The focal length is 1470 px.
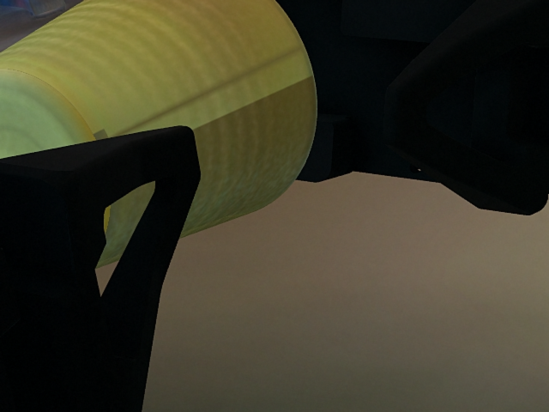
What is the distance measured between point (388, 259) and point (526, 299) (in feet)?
0.319

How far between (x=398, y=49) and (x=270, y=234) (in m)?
0.451

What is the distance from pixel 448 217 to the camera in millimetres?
938

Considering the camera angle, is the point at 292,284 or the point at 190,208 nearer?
the point at 190,208

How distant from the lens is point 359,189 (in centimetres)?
99.7

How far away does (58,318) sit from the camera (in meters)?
0.280

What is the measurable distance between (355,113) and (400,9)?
48 mm

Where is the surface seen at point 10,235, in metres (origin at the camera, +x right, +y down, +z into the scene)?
(-0.051, 0.006, 0.285)

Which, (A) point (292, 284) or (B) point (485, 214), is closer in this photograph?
(A) point (292, 284)

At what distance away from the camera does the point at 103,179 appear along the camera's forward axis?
29.2cm

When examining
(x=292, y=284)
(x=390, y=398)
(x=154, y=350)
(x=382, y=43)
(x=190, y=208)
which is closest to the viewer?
(x=190, y=208)

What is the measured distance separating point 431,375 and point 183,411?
12.5 centimetres

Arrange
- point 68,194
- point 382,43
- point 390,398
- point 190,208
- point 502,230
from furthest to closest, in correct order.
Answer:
point 502,230, point 390,398, point 382,43, point 190,208, point 68,194

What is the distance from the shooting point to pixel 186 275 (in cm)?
86.1

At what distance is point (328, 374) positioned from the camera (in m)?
0.731

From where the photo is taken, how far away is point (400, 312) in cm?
80.0

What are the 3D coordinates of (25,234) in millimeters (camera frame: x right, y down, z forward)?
(-48, 6, 283)

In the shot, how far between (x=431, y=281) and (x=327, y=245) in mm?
84

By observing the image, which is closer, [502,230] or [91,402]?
[91,402]

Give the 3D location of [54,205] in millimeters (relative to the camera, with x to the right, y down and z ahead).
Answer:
(-41, 0, 275)

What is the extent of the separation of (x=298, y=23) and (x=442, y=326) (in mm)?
324

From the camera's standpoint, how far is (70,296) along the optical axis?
0.916 feet

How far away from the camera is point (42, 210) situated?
0.277 meters
